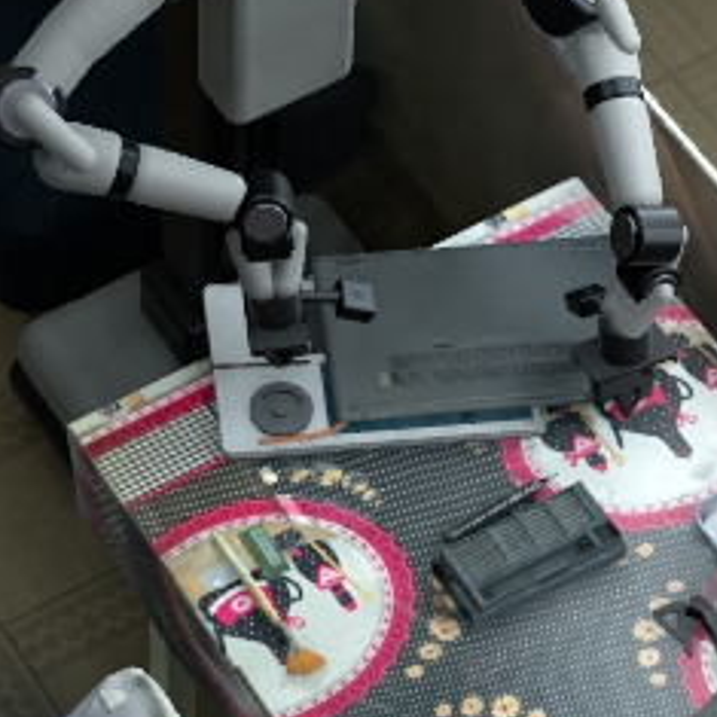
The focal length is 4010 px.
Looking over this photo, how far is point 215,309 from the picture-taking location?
14.873 feet

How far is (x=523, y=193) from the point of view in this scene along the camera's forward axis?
488.8 centimetres

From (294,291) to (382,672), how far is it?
422mm

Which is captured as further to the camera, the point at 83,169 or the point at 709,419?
the point at 709,419

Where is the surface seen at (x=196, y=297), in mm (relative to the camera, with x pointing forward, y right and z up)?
(5084, -205, 77)

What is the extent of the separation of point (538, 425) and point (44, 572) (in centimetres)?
99.8

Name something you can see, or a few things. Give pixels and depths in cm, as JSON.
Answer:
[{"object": "grey laptop", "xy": [279, 407], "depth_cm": 445.0}, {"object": "dark grey bit tray", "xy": [532, 553], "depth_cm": 432.0}, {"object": "dark grey bit case", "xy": [450, 590], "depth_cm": 433.5}]

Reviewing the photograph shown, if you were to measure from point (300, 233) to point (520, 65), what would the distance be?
1.747 ft

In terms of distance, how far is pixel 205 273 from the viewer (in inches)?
198.14

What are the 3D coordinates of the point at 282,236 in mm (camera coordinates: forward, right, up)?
(4262, -81, 130)

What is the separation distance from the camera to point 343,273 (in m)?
4.56

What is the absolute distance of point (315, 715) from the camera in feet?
13.91

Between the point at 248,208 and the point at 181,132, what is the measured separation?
2.104ft

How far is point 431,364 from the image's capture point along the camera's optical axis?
176.46 inches

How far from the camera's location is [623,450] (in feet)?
14.61

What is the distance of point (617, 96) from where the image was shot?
4.30 metres
